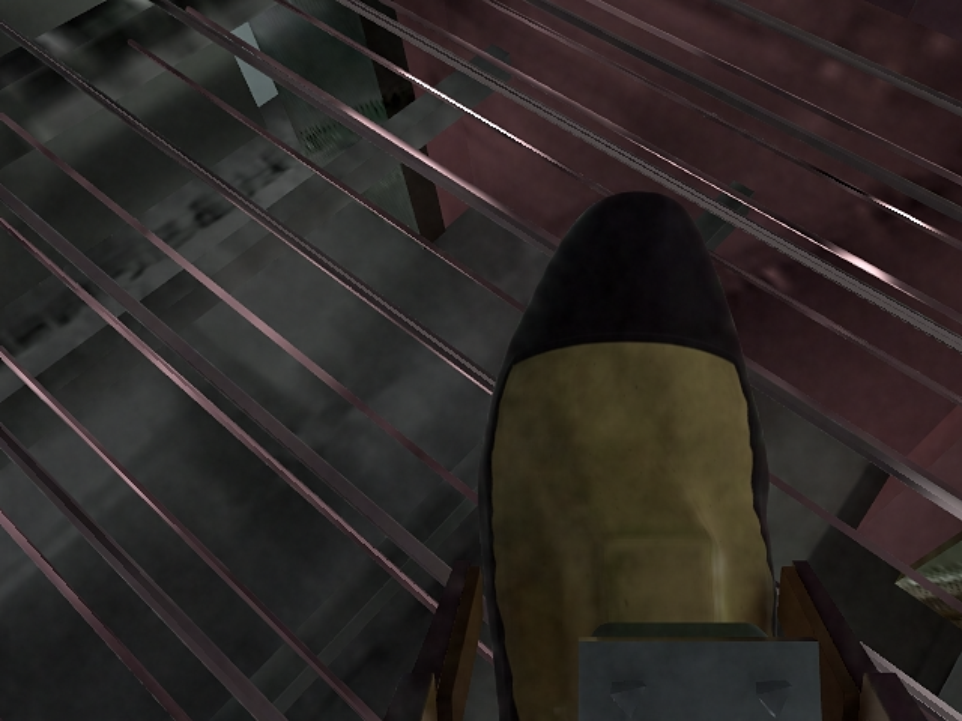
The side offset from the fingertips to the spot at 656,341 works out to 0.011 metres right.
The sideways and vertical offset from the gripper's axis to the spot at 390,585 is 0.128 metres left and 0.149 metres down.
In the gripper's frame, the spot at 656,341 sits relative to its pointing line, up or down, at 0.050 metres up.
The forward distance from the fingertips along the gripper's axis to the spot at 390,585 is 0.230 metres.
